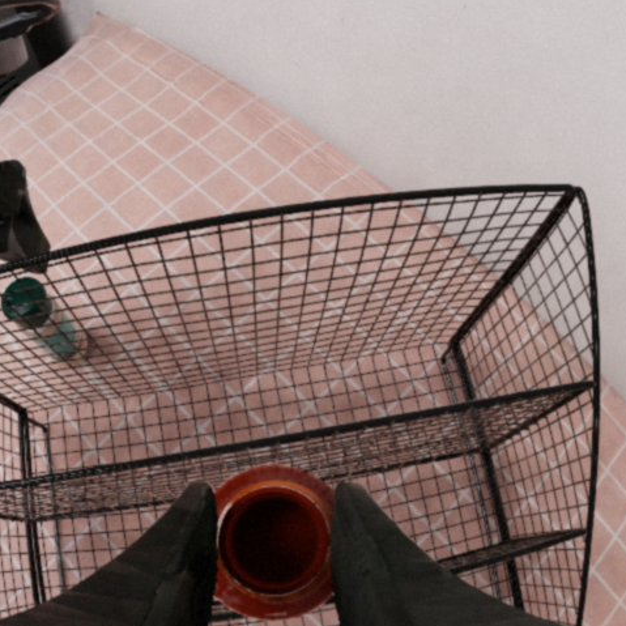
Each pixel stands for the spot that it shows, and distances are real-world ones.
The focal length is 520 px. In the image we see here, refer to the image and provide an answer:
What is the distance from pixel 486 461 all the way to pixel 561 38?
0.299m

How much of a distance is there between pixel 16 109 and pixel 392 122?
18.17 inches

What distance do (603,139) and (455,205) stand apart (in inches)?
6.89

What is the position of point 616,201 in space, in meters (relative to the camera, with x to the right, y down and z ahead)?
(0.219, -0.085, 0.327)

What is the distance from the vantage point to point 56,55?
0.860m

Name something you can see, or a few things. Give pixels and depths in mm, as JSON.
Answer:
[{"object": "black wire rack", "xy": [529, 395], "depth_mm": 226}]

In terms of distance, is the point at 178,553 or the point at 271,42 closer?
the point at 178,553

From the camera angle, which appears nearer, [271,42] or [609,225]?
[609,225]

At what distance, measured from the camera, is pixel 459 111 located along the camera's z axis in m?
0.383

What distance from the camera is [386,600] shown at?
2.49 inches

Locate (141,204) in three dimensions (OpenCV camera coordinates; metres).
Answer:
(-0.167, -0.111, 0.490)

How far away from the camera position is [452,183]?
1.465ft

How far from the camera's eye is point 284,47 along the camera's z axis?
18.34 inches

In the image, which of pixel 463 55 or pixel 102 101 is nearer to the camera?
pixel 463 55

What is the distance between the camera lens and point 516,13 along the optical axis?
0.284 m

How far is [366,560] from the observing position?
76mm

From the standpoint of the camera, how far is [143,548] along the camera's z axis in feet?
0.252

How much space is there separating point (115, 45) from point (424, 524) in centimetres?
65.9
